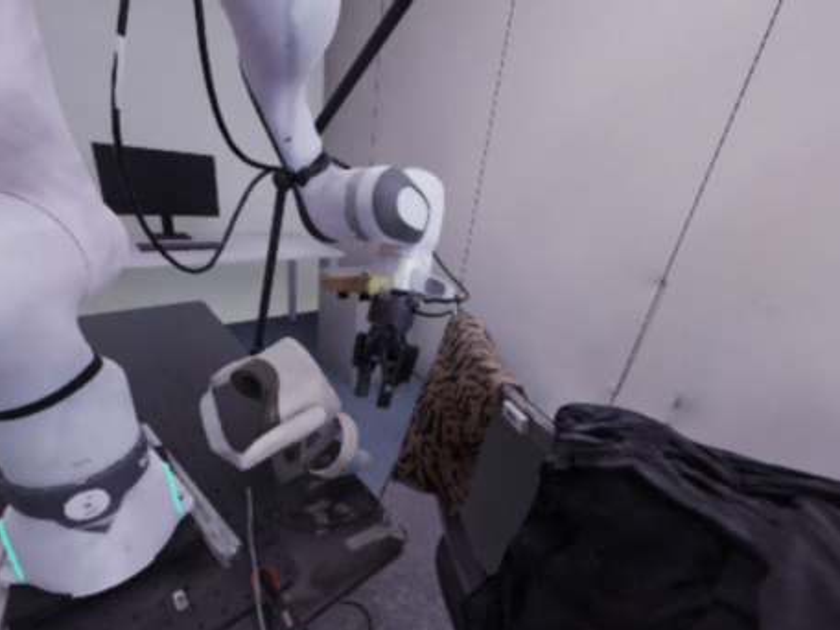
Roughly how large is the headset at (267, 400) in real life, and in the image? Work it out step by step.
Physical span ≈ 17.5 cm
Endpoints: (208, 440), (318, 367)
Apparent span = √((318 − 208)² + (440 − 367)²) = 132 px
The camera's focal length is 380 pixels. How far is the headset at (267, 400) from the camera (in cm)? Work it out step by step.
Depth = focal length × physical span ÷ apparent span = 380 × 17.5 ÷ 132 = 50.4 cm
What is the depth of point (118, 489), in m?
0.384
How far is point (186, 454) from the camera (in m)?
0.632
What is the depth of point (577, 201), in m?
1.627
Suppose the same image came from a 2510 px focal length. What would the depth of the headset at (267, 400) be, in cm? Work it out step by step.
Depth = focal length × physical span ÷ apparent span = 2510 × 17.5 ÷ 132 = 332.8 cm
